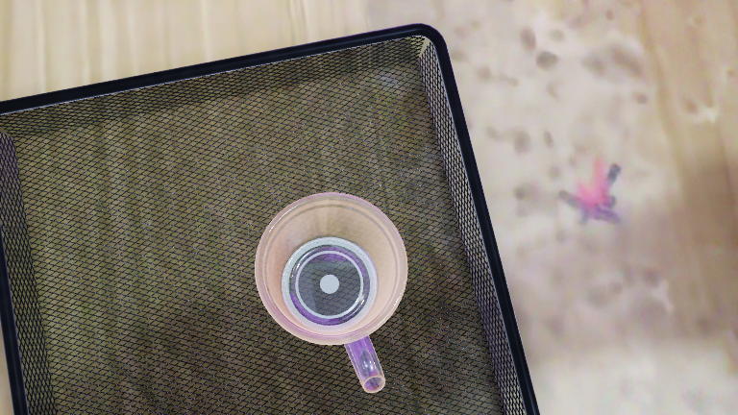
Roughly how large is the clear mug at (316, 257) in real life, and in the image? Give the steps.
Real size ≈ 7.3 cm
Edges: (270, 222), (391, 314)
Size in the image = √((391 - 270)² + (314 - 222)²) = 152 px
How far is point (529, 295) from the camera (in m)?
0.506
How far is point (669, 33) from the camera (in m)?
0.544
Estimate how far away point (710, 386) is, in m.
0.502
